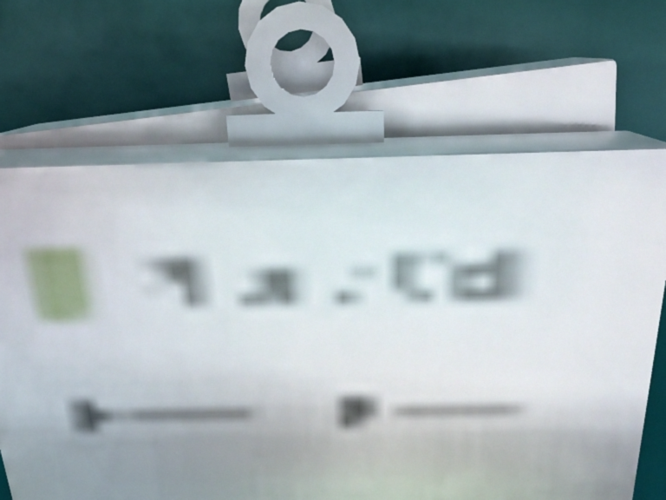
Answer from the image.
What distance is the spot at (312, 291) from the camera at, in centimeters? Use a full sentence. The spot at (312, 291) has a depth from the camera of 6.6 cm.
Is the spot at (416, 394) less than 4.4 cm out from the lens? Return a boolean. false
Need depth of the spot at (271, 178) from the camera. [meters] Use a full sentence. The camera sees the spot at (271, 178) at a depth of 0.062 m.
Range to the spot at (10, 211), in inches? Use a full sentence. From the viewpoint of this photo, the spot at (10, 211) is 2.5 in away.
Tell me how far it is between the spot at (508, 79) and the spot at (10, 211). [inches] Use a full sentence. The segment joining the spot at (508, 79) and the spot at (10, 211) has a length of 2.3 in.
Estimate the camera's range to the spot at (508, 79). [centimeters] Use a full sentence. Relative to the camera, the spot at (508, 79) sits at a depth of 7.2 cm.
